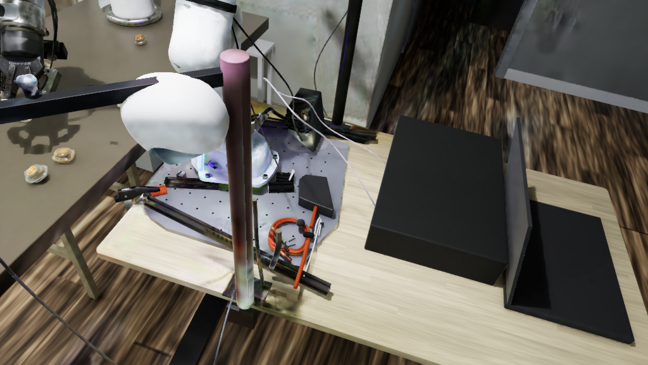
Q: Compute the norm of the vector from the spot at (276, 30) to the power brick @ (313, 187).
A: 1.48 m
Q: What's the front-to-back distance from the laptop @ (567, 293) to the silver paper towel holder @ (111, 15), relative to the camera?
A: 0.50 m
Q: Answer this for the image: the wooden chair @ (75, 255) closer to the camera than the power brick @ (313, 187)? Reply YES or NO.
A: NO
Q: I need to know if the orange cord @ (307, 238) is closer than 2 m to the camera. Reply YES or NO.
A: YES
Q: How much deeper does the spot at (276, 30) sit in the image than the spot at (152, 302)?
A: 0.56 m
